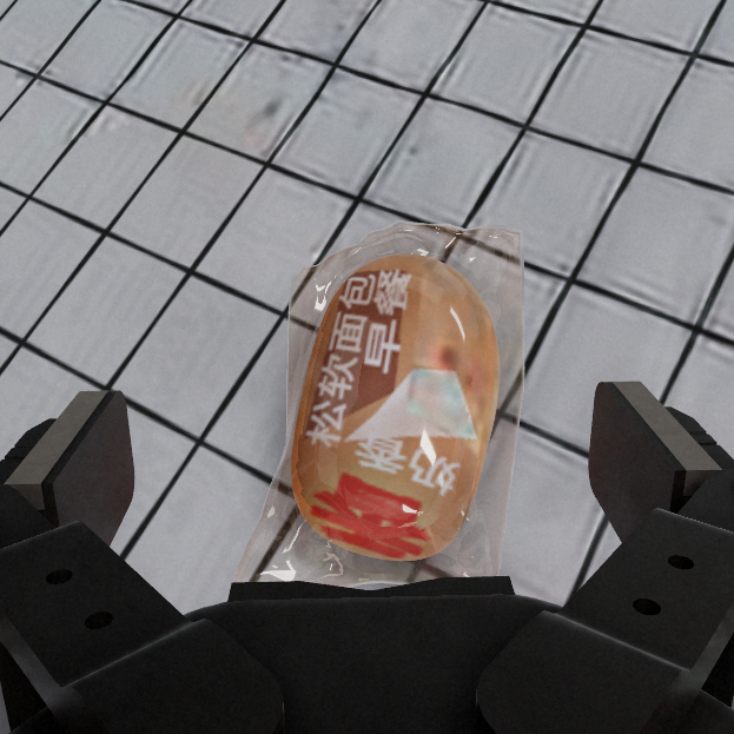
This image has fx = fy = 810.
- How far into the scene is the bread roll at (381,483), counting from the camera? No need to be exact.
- 0.19 meters
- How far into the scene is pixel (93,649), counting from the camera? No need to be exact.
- 0.07 meters
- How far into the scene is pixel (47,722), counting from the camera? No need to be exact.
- 0.07 meters
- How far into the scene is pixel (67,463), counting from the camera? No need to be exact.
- 0.12 meters
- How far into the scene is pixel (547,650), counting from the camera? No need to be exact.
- 0.07 meters
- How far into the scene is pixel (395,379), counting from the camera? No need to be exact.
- 0.20 meters
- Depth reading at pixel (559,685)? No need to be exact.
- 0.06 meters
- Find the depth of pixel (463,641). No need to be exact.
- 0.08 meters
